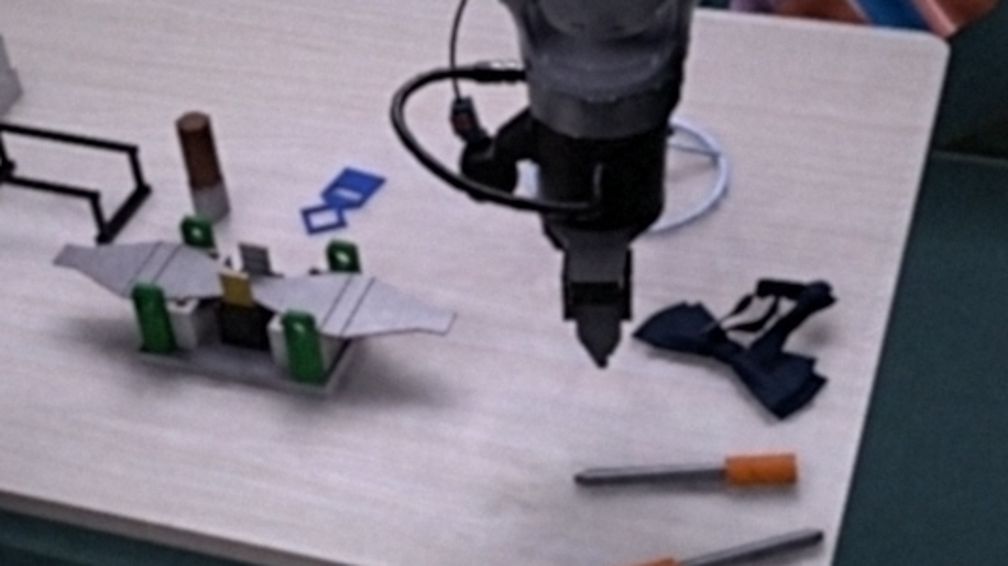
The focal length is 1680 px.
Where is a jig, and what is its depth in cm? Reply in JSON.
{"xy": [208, 353], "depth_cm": 105.5}
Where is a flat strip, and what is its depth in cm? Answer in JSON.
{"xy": [360, 308], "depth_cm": 102.2}
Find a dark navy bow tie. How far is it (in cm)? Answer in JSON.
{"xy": [784, 379], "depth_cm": 99.4}
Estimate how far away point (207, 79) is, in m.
1.30
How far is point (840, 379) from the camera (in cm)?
100.8
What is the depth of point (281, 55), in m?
1.32
